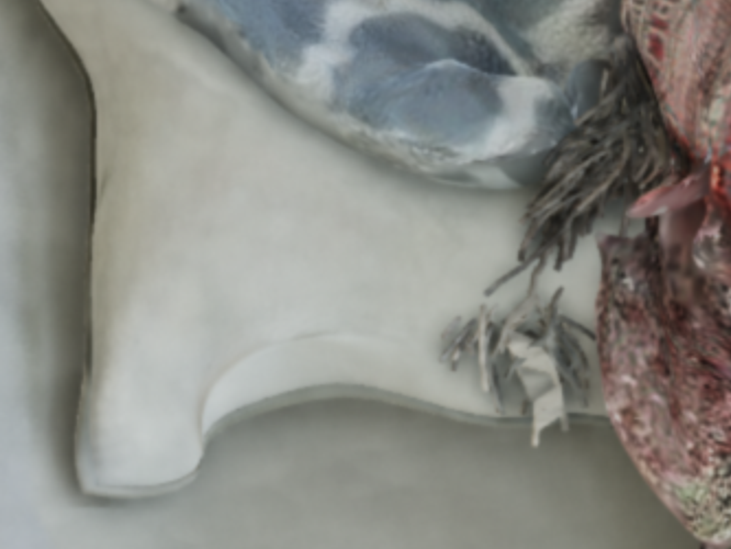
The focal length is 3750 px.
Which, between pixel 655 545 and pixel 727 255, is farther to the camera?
pixel 655 545

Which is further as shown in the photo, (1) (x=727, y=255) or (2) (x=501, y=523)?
(2) (x=501, y=523)

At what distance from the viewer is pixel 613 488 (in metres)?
1.981

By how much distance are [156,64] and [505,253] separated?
0.209 m

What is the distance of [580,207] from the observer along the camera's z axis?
1.873 meters

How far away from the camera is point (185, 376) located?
75.90 inches

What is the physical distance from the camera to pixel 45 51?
2.043m

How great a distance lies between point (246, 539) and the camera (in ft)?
6.469

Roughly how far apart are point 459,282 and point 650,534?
0.180m

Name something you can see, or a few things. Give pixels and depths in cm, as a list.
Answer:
- pillow (240,262): 192.0 cm

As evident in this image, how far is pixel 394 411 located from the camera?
1.997 m

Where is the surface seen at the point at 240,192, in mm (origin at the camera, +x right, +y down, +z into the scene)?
(-64, -42, 1918)

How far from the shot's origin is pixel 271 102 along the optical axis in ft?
6.336

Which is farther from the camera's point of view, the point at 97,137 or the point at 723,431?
the point at 97,137

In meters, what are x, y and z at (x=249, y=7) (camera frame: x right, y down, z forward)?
(-0.059, -0.136, 1.911)

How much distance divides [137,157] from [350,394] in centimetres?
16.6

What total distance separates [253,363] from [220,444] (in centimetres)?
8.8

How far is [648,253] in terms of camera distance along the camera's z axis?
1892 mm
